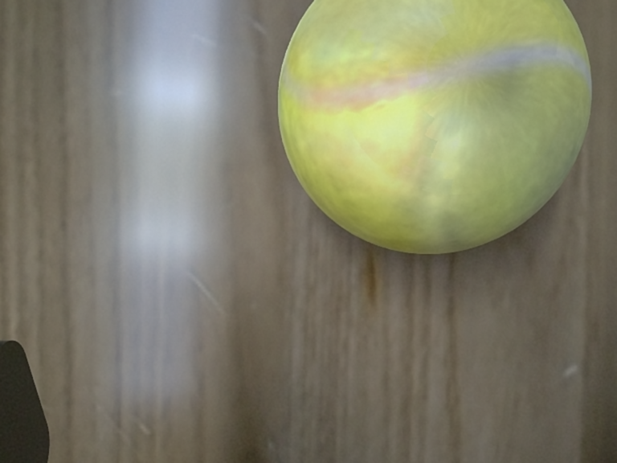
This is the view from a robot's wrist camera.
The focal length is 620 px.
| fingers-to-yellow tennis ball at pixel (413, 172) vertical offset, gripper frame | up: 10 mm |
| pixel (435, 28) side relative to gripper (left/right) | right |
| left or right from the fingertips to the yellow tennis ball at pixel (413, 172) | right |
